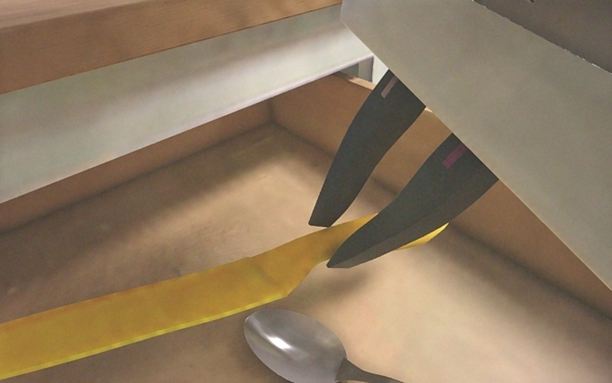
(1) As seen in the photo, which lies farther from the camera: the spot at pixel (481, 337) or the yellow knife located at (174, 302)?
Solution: The spot at pixel (481, 337)
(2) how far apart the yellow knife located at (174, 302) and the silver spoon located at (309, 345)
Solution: Roughly 10.0 centimetres
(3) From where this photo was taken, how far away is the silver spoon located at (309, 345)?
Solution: Roughly 22.4 centimetres
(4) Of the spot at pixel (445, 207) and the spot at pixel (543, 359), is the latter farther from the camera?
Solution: Yes
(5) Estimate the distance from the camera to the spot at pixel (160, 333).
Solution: Roughly 16.0 centimetres
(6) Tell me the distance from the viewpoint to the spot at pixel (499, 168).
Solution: Roughly 10.9 centimetres
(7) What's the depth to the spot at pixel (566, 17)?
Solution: Roughly 10.1 centimetres
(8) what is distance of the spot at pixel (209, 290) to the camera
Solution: Roughly 17.7 centimetres
